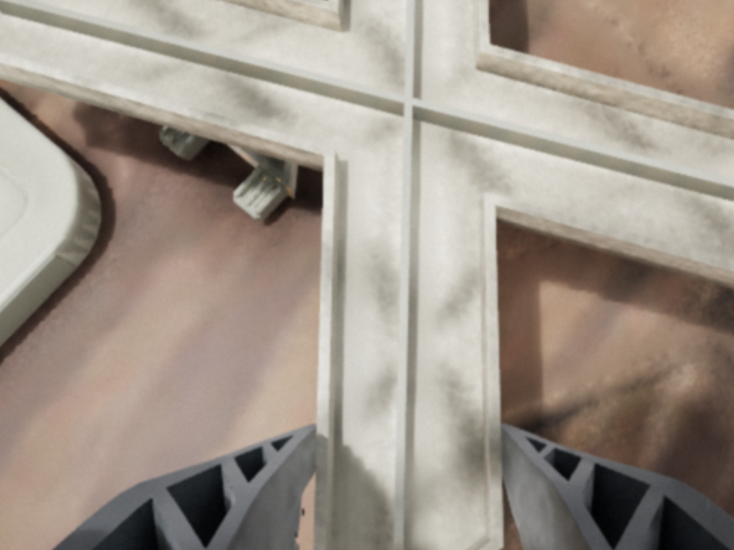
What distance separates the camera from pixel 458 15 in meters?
0.139

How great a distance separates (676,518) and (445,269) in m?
0.063

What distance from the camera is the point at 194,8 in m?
0.143

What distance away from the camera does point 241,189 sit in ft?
0.581

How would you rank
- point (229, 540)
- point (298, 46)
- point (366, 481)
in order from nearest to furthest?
1. point (229, 540)
2. point (366, 481)
3. point (298, 46)

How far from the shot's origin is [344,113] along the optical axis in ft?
0.442

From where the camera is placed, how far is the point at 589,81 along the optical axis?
0.127 m

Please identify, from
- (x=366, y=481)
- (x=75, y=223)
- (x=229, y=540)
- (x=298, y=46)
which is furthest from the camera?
(x=75, y=223)

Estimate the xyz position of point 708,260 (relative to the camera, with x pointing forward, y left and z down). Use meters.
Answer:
(0.116, -0.062, -0.003)

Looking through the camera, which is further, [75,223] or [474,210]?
[75,223]

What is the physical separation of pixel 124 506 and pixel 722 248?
111 mm

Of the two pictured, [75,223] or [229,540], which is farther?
[75,223]

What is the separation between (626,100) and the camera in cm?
12.8

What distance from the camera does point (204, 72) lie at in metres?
0.139

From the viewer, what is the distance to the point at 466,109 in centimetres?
13.3

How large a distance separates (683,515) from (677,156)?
0.080m

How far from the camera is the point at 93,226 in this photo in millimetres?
181

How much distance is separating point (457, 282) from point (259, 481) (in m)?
0.057

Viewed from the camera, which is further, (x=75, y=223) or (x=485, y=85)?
(x=75, y=223)

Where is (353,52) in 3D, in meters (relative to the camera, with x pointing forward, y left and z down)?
(0.138, 0.003, -0.046)

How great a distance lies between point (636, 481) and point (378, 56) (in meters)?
0.096

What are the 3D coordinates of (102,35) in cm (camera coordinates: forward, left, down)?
(14.1, 5.4, -4.9)

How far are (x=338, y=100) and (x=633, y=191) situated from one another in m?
0.061
